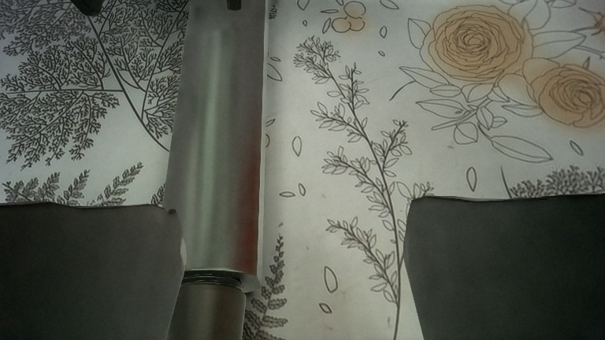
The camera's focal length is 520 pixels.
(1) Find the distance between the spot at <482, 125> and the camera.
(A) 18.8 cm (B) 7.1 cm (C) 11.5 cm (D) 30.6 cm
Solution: A
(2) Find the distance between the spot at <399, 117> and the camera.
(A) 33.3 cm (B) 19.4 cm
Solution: B
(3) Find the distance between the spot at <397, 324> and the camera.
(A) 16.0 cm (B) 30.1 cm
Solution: A
